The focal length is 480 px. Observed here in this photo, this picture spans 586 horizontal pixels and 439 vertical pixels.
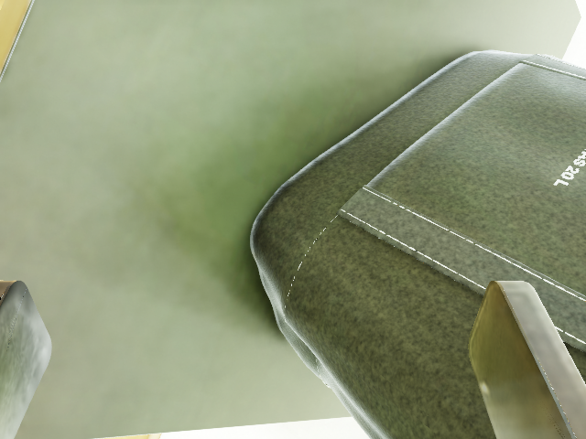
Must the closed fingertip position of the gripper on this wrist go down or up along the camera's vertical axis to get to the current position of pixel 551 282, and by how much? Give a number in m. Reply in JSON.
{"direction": "down", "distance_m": 0.023}

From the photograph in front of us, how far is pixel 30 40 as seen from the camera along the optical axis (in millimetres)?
220

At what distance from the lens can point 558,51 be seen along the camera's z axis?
0.596 m

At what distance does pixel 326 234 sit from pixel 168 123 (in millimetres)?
119

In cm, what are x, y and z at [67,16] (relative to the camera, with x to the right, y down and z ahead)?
(-10.6, -9.5, 22.7)

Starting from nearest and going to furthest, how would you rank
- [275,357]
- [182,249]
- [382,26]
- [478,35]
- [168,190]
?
[168,190], [182,249], [382,26], [275,357], [478,35]

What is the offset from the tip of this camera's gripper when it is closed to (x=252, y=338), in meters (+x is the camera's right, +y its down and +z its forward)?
(-0.026, 0.085, 0.281)

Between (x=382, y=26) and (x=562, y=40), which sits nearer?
(x=382, y=26)

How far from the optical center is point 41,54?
0.738ft

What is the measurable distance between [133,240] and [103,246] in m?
0.018

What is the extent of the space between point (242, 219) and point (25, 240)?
0.451 feet

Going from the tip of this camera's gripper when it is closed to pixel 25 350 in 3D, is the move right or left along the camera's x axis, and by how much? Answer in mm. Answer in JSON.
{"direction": "left", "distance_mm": 43}

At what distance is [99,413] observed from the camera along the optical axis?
1.020 feet

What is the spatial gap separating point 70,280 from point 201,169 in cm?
9.9

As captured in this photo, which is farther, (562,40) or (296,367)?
(562,40)

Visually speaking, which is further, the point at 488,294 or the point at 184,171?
the point at 184,171

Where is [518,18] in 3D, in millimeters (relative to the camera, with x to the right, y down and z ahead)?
(236, -210, 505)

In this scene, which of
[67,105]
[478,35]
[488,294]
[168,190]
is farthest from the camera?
[478,35]

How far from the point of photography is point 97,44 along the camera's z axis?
240 millimetres

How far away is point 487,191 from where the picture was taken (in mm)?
307

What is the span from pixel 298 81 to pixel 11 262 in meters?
0.207

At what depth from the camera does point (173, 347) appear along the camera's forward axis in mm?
335

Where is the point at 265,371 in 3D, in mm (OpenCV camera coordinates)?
(-24, 130, 410)

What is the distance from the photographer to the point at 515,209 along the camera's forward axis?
11.56 inches

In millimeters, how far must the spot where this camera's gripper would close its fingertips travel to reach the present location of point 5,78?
183

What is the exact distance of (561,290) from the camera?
25.6 cm

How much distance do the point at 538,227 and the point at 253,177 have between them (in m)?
0.182
